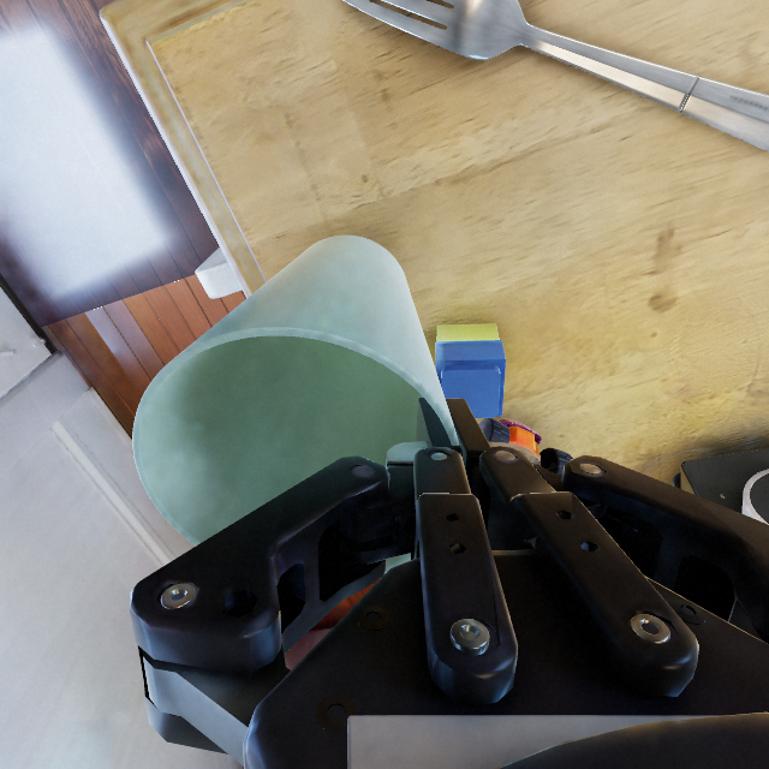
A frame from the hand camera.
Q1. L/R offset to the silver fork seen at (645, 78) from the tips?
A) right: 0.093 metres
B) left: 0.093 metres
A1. A

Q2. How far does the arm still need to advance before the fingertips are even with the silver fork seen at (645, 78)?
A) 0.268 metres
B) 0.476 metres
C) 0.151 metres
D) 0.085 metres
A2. D

